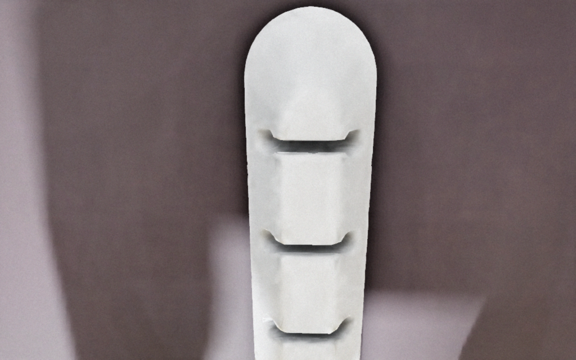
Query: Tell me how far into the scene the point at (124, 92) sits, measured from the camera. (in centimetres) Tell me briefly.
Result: The estimated depth of the point at (124, 92) from the camera is 7.3 centimetres.
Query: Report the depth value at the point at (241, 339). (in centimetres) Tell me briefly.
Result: Measured from the camera, the point at (241, 339) is 9.0 centimetres away.
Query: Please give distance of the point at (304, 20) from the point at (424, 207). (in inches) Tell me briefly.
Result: Straight-line distance, the point at (304, 20) to the point at (424, 207): 1.5 inches.
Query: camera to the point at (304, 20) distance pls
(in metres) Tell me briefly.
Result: From the lens, the point at (304, 20) is about 0.061 metres away.
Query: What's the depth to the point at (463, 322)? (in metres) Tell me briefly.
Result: The camera is separated from the point at (463, 322) by 0.086 metres.
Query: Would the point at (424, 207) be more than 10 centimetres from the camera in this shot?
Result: no
